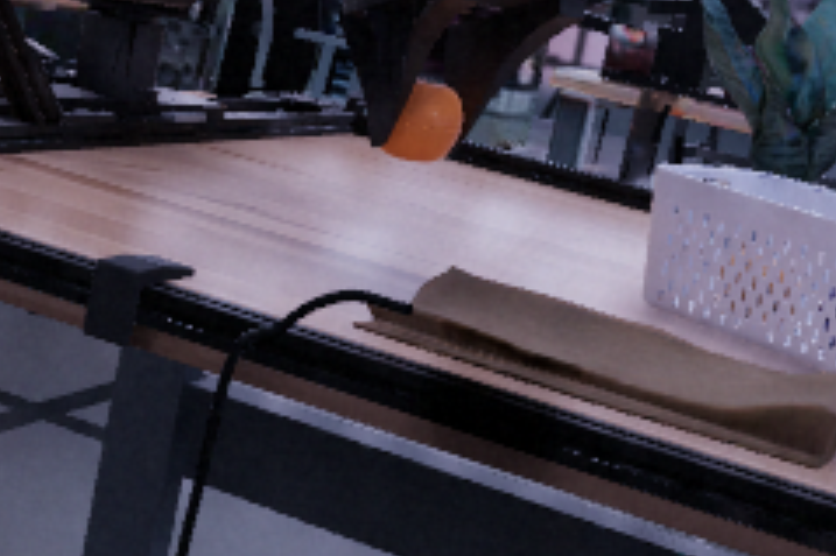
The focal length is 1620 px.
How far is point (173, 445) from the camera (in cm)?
159.8
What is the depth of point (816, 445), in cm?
72.0
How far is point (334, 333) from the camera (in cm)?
77.0
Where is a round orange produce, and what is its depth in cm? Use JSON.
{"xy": [424, 113], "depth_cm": 91.1}
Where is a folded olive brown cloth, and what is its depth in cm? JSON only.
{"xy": [494, 344], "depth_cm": 77.7}
